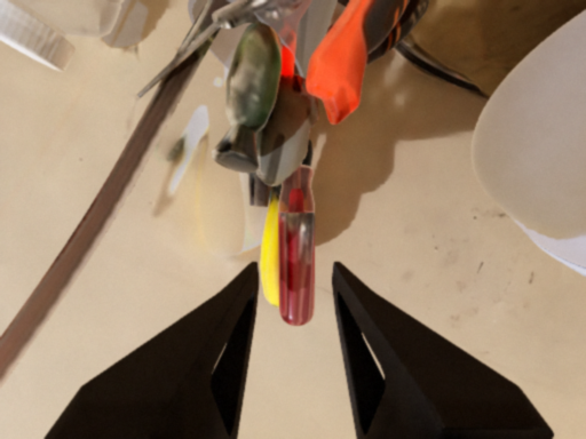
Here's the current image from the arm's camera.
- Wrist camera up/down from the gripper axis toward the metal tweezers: Up.
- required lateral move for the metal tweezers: Left.
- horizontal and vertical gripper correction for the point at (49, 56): 13.3 cm to the left; 9.7 cm up.
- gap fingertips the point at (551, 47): 16.2 cm.
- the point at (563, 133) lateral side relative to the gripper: Right.
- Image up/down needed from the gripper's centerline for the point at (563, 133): Up.
